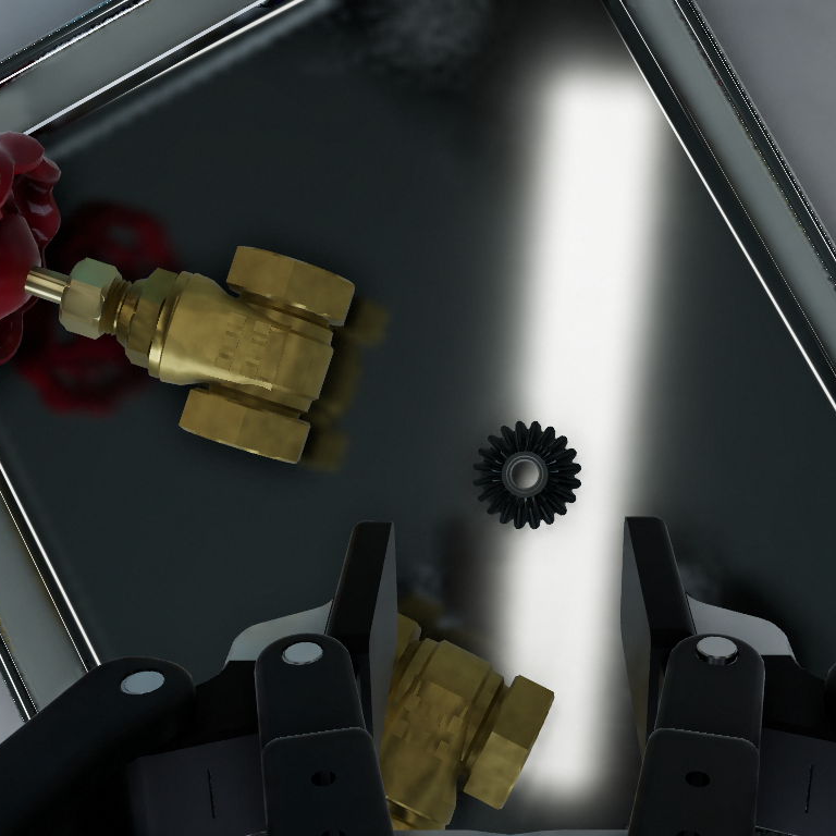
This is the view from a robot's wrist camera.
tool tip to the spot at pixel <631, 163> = 91 mm.
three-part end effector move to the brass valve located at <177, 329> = 60 mm to the left, 30 mm up, 36 mm forward.
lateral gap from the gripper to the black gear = 5 mm to the right.
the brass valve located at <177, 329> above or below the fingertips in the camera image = Above.
